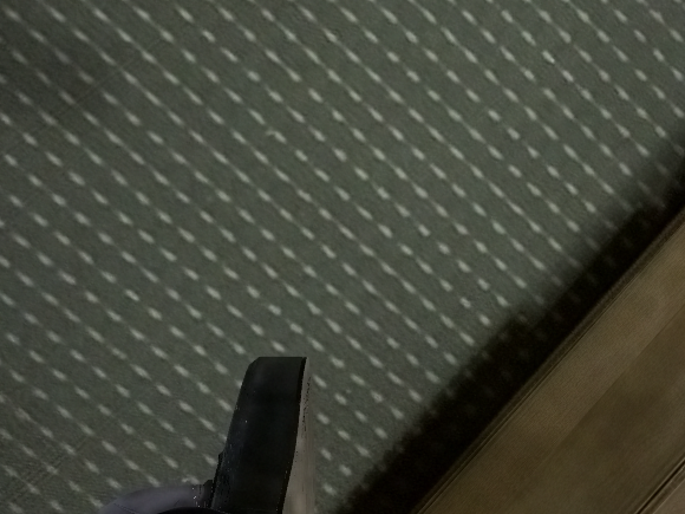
distance from camera to the surface at (549,312): 127 cm
the surface at (254,25) camera distance: 117 cm
range the surface at (92,47) to the surface at (382,43): 26 cm
camera range to the surface at (57,245): 120 cm
depth of the surface at (339,509): 129 cm
